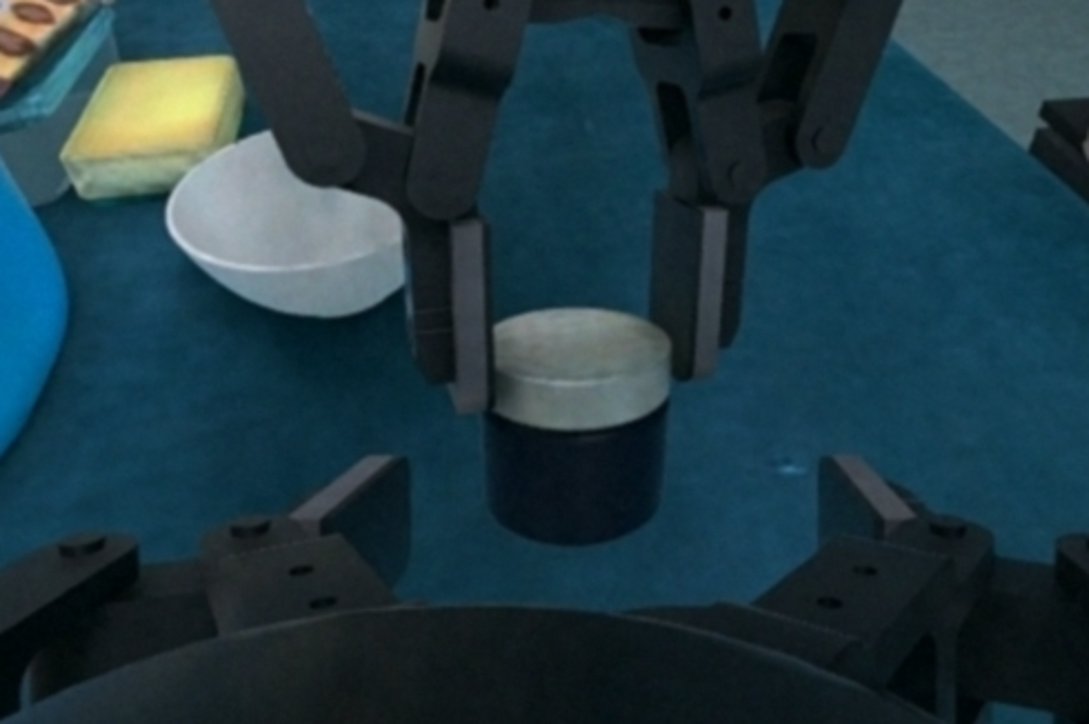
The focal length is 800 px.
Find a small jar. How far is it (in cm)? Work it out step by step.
Pixel: (527, 478)
Edges: (482, 481), (666, 468)
Size in the image = sqrt((666 - 482)^2 + (481 - 468)^2) = 184 px
True size: about 3.8 cm
Distance from the camera = focal length * true size / size in the image = 800 * 3.8 / 184 = 16.5 cm
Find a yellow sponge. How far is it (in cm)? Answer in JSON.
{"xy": [125, 118], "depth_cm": 42.6}
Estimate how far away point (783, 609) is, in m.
0.07
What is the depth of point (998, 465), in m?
0.30
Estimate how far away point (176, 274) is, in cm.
37.5
